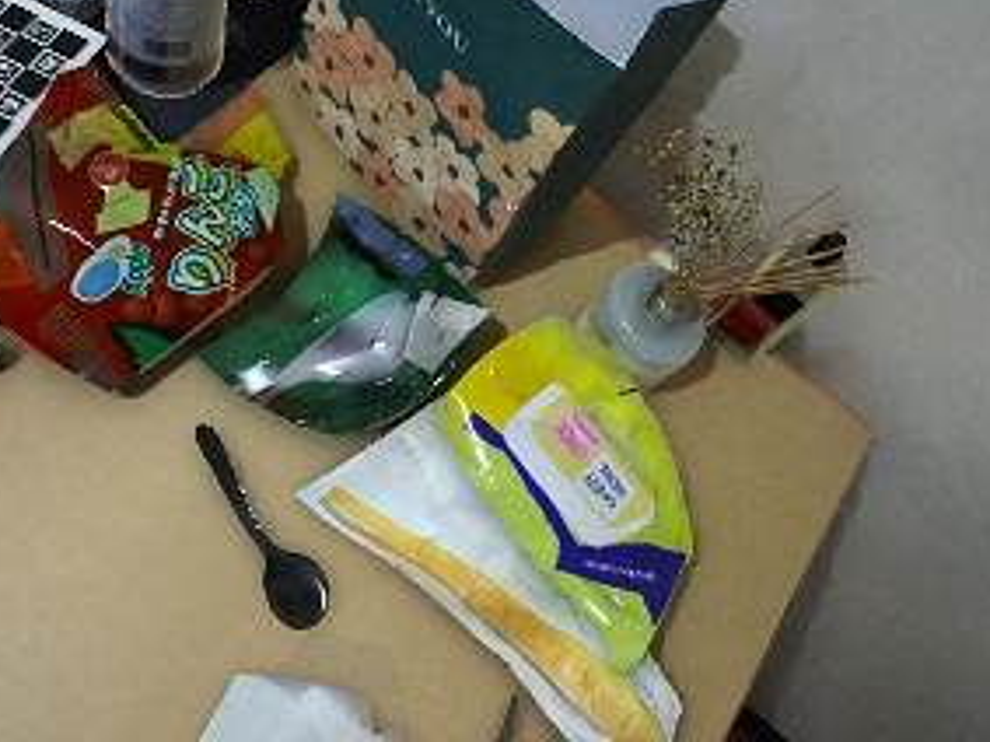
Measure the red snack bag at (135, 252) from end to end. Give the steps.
True size ≈ 16.2 cm
Opposite edges: (0, 158), (219, 311)
Size in pixels = √((219 - 0)² + (311 - 158)²) = 267 px
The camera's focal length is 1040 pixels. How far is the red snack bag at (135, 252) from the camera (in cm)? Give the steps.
Distance = focal length · true size / size in pixels = 1040 · 16.2 / 267 = 63.1 cm
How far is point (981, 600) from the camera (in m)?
0.934
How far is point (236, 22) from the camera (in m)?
0.796
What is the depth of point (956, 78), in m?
0.609
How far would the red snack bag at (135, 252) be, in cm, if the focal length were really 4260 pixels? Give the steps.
Distance = focal length · true size / size in pixels = 4260 · 16.2 / 267 = 258.5 cm
